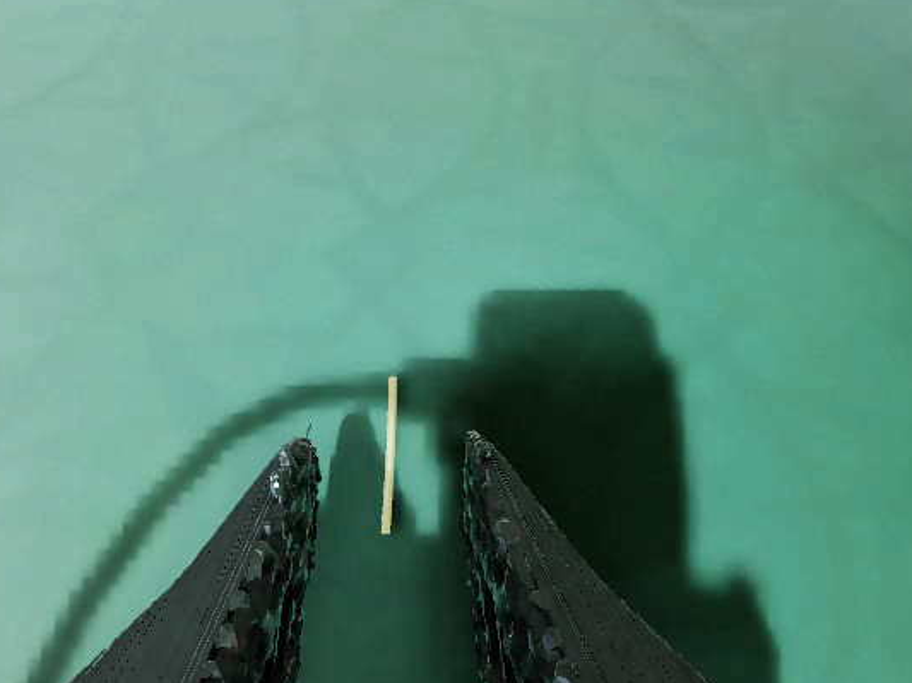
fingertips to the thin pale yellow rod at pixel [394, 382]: 30 mm
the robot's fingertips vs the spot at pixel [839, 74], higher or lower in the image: lower
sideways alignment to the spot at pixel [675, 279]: right 77 mm
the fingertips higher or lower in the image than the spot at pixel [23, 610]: higher
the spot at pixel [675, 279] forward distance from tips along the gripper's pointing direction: 54 mm
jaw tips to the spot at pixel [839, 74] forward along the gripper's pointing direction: 114 mm
